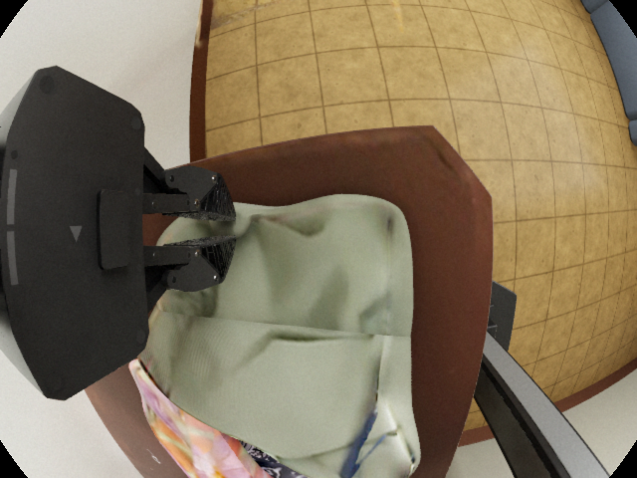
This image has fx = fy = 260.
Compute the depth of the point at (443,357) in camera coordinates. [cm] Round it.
Approximately 25 centimetres.
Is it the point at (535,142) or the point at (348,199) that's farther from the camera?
The point at (535,142) lies farther out.
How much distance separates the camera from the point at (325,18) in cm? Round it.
The camera is 94 centimetres from the point at (325,18).
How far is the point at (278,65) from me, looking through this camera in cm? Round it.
It's about 101 centimetres away.
